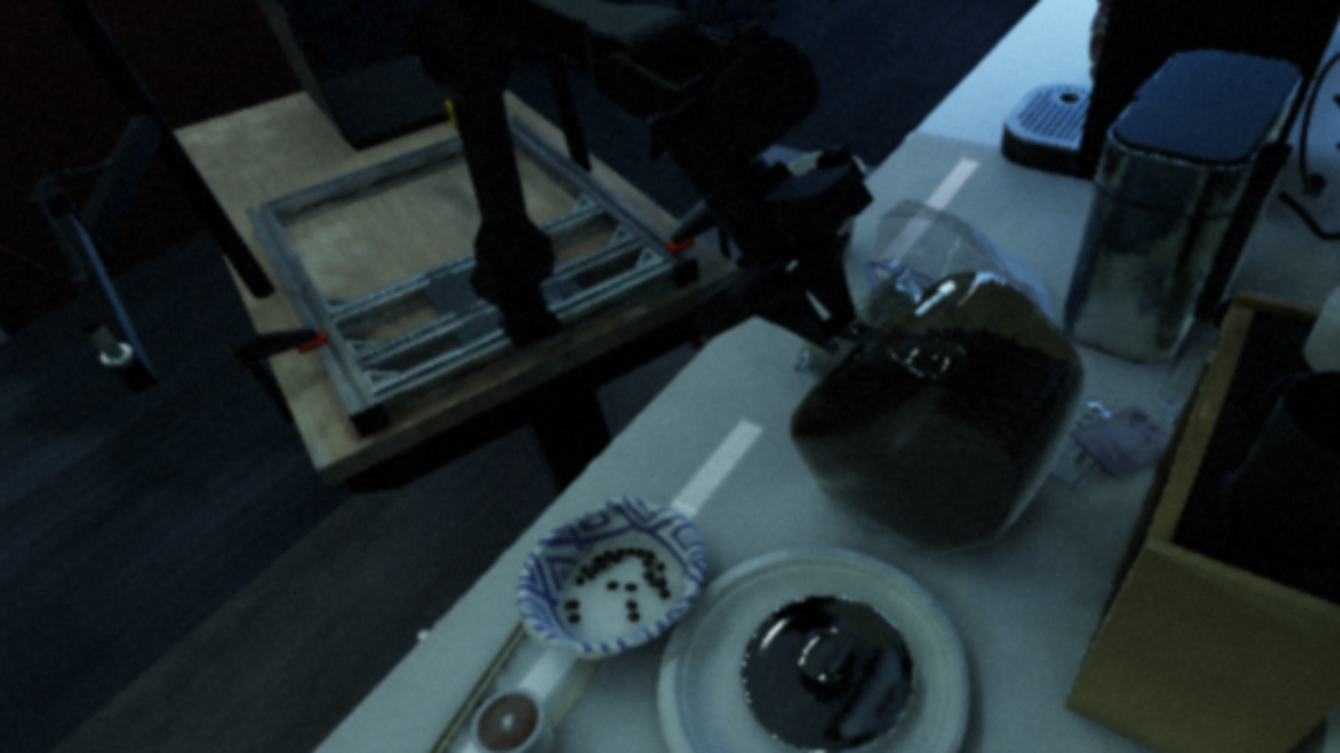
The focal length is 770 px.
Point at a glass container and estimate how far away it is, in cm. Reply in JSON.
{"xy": [919, 385], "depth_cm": 53.2}
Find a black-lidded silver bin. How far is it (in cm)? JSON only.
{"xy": [1212, 195], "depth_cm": 65.2}
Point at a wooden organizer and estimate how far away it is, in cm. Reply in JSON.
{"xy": [1209, 688], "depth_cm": 45.7}
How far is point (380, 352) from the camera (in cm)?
100.6
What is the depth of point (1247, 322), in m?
0.537
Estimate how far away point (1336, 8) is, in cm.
78.8
